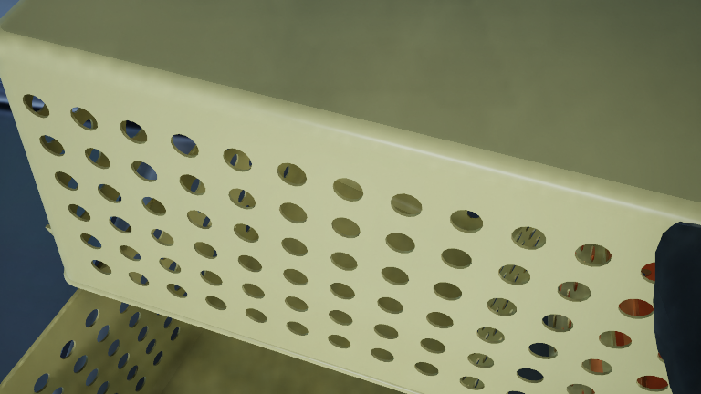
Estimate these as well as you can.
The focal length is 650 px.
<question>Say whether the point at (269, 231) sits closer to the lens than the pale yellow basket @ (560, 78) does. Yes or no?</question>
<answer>No</answer>
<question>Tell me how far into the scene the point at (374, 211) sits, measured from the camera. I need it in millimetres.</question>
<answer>168 millimetres</answer>
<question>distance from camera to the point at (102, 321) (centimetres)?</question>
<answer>27.8 centimetres</answer>
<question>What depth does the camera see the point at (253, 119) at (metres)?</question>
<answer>0.158 metres</answer>
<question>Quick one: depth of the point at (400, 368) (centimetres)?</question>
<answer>22.1 centimetres</answer>
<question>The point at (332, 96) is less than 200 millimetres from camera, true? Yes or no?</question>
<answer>Yes</answer>
